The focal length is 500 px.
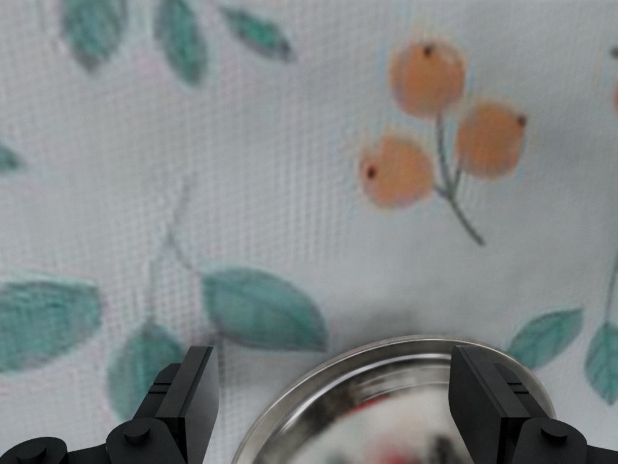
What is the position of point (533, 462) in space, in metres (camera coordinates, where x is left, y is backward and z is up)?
(-0.042, -0.094, -0.043)

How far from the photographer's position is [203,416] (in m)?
0.13

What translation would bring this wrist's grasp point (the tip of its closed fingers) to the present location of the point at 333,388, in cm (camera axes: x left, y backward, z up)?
(-0.1, -1.7, -0.9)

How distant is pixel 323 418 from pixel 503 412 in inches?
2.65

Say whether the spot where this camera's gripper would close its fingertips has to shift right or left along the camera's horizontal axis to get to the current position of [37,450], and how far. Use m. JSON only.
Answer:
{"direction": "left", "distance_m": 0.059}

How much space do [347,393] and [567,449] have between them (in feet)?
0.25

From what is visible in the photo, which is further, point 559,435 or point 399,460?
point 399,460

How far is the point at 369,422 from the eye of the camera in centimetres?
15.6

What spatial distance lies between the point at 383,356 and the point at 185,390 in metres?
0.07

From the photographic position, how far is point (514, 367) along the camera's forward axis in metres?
0.18

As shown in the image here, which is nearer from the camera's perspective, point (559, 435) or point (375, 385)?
point (559, 435)

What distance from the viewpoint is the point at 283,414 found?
16.6 centimetres

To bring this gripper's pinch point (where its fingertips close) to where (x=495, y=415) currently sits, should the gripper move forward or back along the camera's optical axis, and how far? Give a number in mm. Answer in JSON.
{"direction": "back", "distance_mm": 35}

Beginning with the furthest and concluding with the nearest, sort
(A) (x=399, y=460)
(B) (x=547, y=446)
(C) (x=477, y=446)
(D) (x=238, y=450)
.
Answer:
1. (D) (x=238, y=450)
2. (A) (x=399, y=460)
3. (C) (x=477, y=446)
4. (B) (x=547, y=446)

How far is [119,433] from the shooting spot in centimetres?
10.2

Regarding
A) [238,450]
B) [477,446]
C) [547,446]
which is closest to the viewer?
[547,446]

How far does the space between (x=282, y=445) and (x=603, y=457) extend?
3.81 inches

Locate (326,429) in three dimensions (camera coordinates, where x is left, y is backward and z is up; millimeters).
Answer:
(-5, -161, -63)

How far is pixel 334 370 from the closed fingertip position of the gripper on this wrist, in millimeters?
16

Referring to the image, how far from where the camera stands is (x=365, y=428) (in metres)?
0.15

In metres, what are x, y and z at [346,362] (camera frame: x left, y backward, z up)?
(-0.012, -0.164, -0.043)

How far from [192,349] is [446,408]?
0.08 meters

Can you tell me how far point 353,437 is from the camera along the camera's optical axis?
155 mm

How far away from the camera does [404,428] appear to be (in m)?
0.15

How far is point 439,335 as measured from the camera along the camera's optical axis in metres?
0.17

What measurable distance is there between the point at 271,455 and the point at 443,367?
0.07m

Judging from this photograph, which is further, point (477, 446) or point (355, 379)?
point (355, 379)
